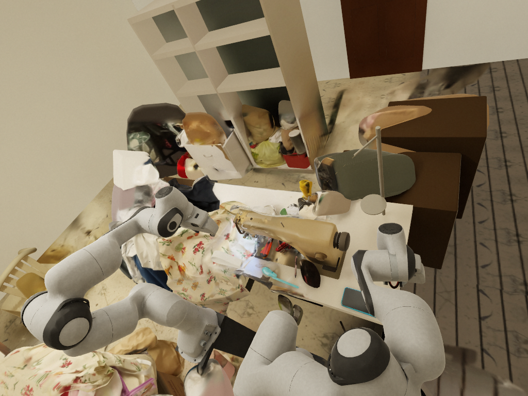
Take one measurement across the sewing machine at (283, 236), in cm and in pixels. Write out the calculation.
Real span ≈ 51.8 cm
Edges: (234, 223), (345, 254)
Span in the image = √((345 − 234)² + (254 − 223)²) = 115 px
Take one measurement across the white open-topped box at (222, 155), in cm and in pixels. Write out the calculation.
Real span ≈ 53.0 cm
Edges: (199, 168), (243, 145)
Span in the image = √((243 − 199)² + (168 − 145)²) = 50 px
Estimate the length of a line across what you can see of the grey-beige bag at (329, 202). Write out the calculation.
Real span ≈ 17.8 cm
Edges: (314, 204), (351, 200)
Span in the image = √((351 − 314)² + (204 − 200)²) = 37 px
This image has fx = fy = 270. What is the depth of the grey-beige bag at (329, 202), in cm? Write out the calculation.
Distance from the camera = focal length × real span ÷ span in the image = 270 × 17.8 ÷ 37 = 129.9 cm
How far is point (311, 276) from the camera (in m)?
1.164
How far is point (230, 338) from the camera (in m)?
1.316
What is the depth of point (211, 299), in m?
1.450
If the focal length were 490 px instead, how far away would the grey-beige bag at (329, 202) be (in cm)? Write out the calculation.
Distance from the camera = focal length × real span ÷ span in the image = 490 × 17.8 ÷ 37 = 235.7 cm
